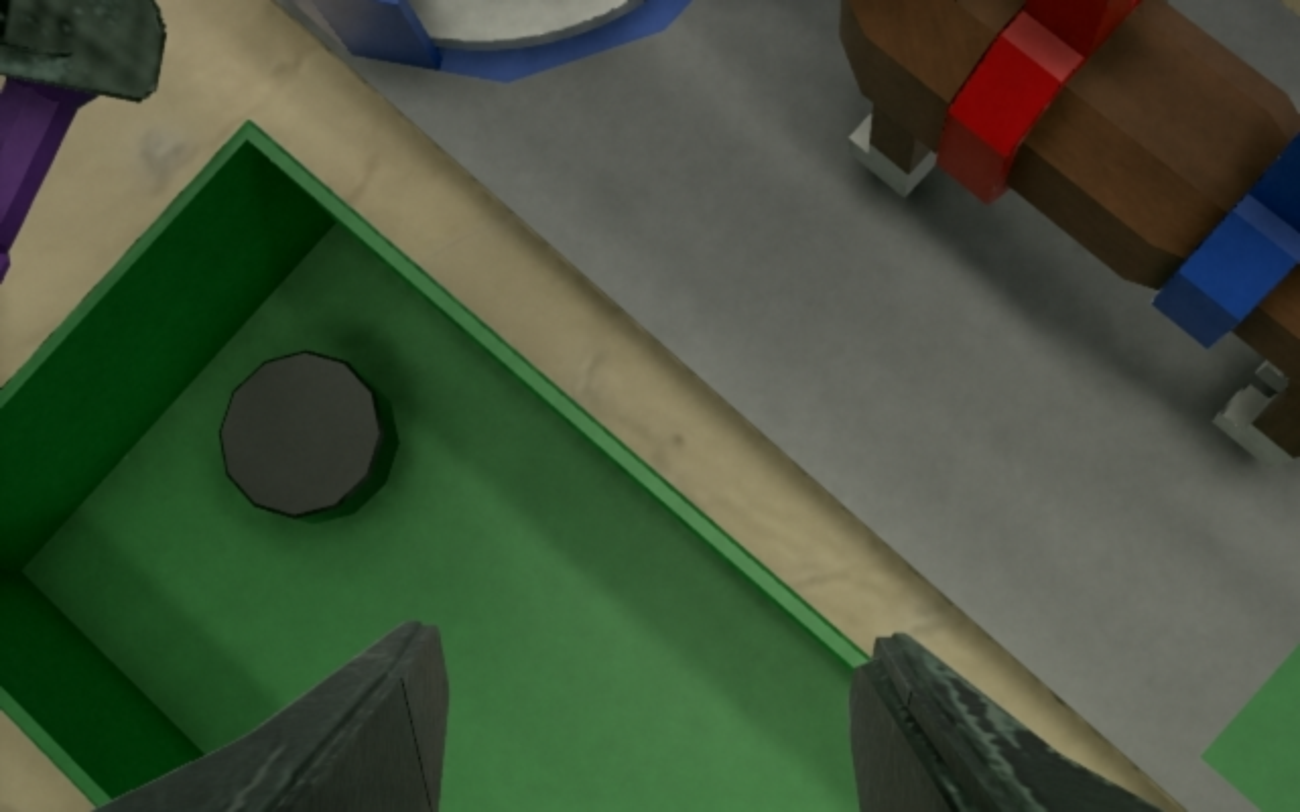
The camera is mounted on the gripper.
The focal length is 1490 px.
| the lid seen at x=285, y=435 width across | 1.7 in |
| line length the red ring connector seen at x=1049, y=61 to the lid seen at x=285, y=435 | 8.1 in |
